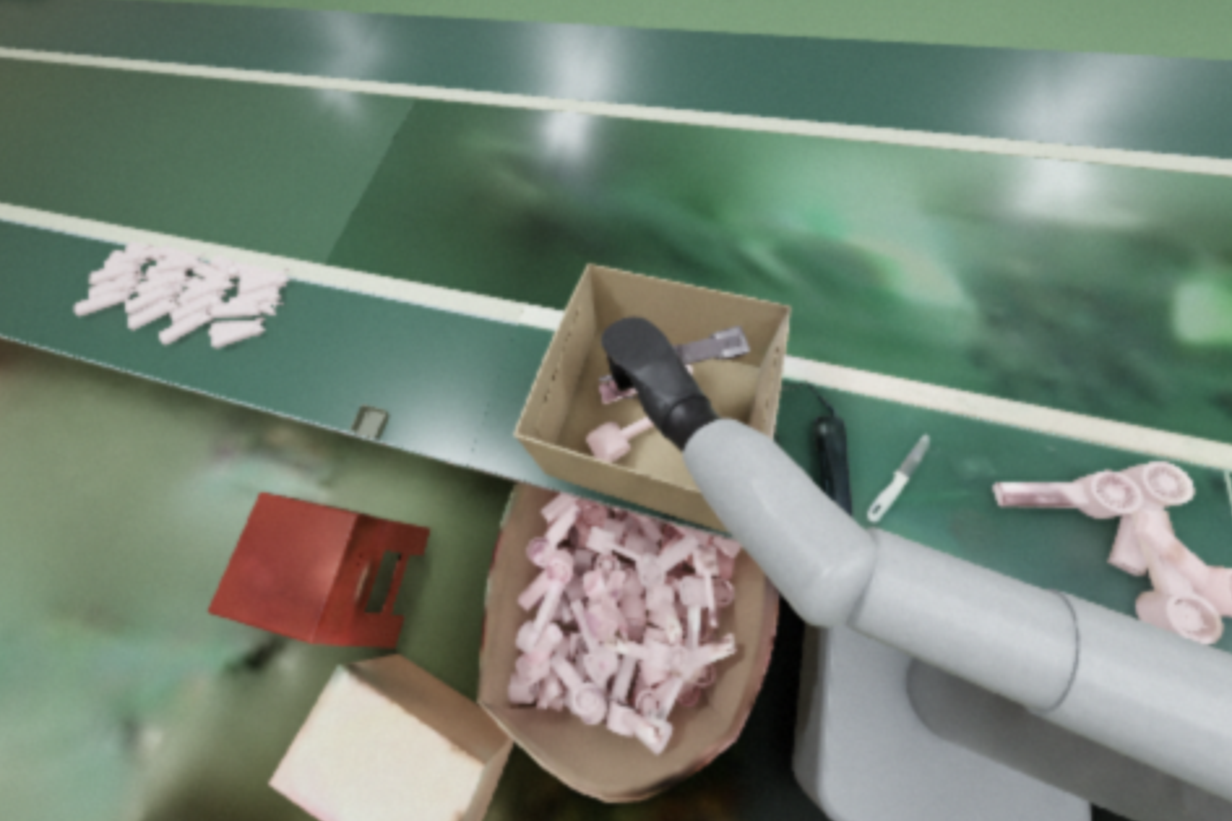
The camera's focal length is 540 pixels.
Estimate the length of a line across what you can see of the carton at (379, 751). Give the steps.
Actual size ≈ 47.0 cm
Opposite edges: (312, 708), (483, 818)
Size in the image = √((483 - 312)² + (818 - 708)²) = 203 px
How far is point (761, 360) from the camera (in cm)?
96.3
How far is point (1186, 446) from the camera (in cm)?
84.0
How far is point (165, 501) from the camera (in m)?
1.837
